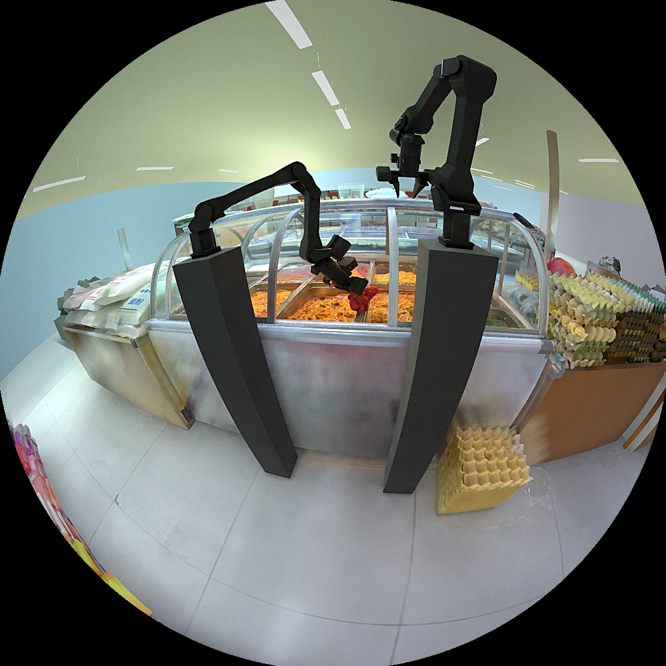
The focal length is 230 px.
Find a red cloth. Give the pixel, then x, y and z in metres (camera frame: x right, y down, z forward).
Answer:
[356, 306], at (0.084, -0.095, 0.816)

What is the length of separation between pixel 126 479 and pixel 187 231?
5.170ft

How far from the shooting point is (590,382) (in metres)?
0.499

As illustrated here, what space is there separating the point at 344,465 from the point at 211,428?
2.846 feet

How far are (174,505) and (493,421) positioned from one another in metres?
1.585

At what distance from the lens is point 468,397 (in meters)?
0.705

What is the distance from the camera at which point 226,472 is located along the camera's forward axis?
100.4cm

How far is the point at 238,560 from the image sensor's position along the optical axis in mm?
595

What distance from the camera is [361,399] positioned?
31.56 inches

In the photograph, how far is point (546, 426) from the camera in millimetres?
652

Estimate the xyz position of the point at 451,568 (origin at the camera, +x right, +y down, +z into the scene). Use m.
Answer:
(0.487, 0.965, 0.508)

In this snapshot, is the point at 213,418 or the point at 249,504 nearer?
the point at 249,504

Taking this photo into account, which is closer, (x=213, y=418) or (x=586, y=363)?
(x=586, y=363)

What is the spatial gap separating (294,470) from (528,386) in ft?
3.677

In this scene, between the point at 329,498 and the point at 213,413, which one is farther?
the point at 213,413

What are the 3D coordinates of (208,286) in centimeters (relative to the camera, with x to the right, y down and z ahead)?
(-29.9, -11.2, 49.7)

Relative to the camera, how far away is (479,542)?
1.883ft

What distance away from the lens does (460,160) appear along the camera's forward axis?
0.297 m
